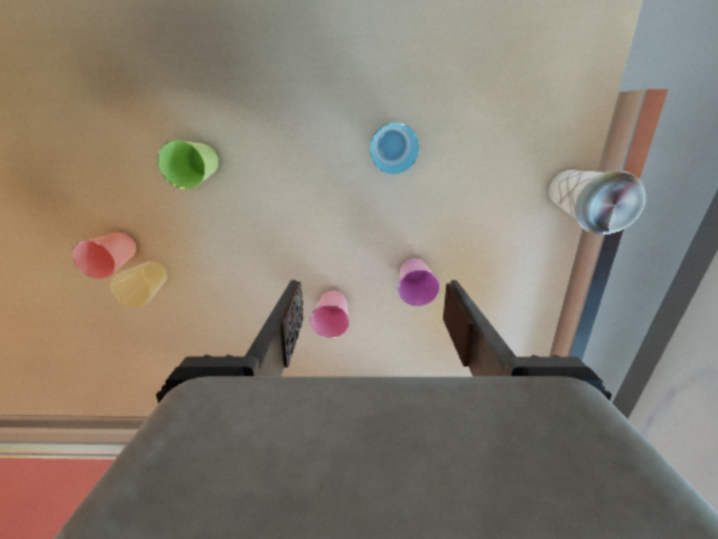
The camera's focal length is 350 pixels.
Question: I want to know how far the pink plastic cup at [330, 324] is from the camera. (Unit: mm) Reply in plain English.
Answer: The picture puts the pink plastic cup at [330, 324] at a depth of 709 millimetres.

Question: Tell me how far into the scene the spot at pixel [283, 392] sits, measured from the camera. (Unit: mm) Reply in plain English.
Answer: Measured from the camera, the spot at pixel [283, 392] is 102 millimetres away.

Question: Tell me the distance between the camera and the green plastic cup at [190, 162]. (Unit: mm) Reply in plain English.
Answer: The green plastic cup at [190, 162] lies at roughly 624 millimetres from the camera.

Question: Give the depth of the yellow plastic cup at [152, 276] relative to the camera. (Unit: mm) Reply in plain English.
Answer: Looking through the camera, the yellow plastic cup at [152, 276] is about 665 millimetres away.

